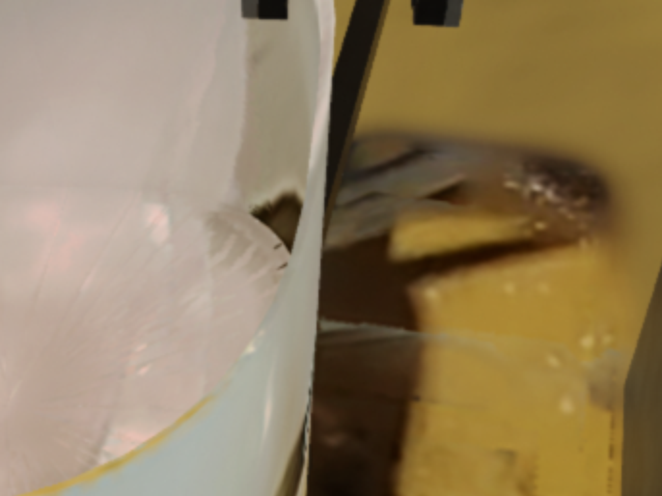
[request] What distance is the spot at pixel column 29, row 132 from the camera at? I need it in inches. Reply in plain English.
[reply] It's roughly 21.8 inches from the lens.
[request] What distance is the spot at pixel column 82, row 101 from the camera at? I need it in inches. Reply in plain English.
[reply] It's roughly 21.2 inches from the lens.
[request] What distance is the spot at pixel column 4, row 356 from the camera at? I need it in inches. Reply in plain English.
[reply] It's roughly 20.4 inches from the lens.
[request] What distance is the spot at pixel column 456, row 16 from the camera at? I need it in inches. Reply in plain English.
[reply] It's roughly 13.7 inches from the lens.
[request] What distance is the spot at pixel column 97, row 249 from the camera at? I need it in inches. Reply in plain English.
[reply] It's roughly 21.8 inches from the lens.
